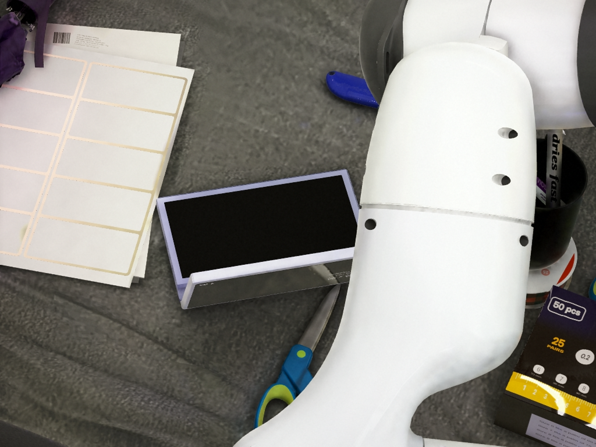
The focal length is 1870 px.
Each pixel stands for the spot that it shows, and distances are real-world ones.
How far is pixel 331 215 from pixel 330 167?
6.7 centimetres

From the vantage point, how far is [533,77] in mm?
1198

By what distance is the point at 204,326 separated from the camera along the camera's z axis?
5.724 ft

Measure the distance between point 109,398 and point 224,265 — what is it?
18.1cm

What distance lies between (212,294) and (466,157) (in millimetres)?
601

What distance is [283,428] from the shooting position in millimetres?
1148

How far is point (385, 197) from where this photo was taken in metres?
1.143

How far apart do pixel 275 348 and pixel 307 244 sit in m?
0.118

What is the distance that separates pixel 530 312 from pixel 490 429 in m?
0.137

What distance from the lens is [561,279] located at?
1.765 metres

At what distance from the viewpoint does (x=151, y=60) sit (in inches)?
76.16

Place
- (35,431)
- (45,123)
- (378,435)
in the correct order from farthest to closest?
(45,123)
(35,431)
(378,435)

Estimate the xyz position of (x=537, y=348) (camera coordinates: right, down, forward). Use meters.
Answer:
(0.215, 0.113, 1.680)

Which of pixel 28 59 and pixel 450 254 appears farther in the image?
pixel 28 59

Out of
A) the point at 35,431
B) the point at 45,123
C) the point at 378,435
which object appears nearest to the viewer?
the point at 378,435

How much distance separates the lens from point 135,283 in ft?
5.806

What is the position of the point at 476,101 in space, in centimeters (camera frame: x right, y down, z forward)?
(10.8, -7.4, 113.5)

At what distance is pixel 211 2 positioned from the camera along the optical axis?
1992 millimetres

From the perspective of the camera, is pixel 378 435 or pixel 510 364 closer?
pixel 378 435

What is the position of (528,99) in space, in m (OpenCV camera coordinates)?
(0.143, -0.077, 1.161)

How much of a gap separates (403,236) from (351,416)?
11.3 centimetres

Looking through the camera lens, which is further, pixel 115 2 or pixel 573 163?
pixel 115 2

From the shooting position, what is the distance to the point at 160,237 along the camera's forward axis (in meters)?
1.803
